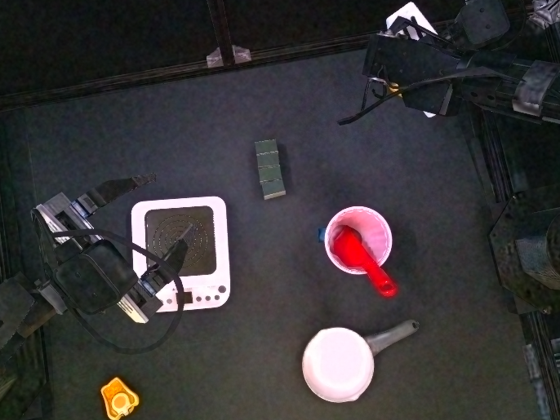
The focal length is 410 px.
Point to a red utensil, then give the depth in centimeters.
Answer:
[348, 242], 66.3 centimeters

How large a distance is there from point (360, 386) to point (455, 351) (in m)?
0.174

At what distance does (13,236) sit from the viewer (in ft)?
2.326

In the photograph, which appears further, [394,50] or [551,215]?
[551,215]

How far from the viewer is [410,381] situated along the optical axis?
27.00 inches

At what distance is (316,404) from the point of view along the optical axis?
0.680 m

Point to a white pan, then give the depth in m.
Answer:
(340, 374), 0.683 m

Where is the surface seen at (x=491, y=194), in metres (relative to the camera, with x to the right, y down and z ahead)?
(0.376, -0.028, 0.726)

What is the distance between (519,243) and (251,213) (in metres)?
0.444

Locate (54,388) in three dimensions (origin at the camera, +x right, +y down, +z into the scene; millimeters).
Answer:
(-367, 291, 678)

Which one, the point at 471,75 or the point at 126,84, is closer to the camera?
the point at 471,75

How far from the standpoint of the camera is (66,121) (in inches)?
28.87

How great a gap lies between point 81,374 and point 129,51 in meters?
0.529

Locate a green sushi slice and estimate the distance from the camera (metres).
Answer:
[266, 163], 0.690 metres

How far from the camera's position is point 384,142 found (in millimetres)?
736

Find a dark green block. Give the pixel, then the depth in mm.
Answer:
[269, 191], 685 mm

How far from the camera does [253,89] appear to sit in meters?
0.745

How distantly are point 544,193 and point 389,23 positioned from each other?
386 millimetres

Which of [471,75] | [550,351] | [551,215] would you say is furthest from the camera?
[550,351]

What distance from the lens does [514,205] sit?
677 millimetres

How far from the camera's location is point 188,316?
69.5 centimetres
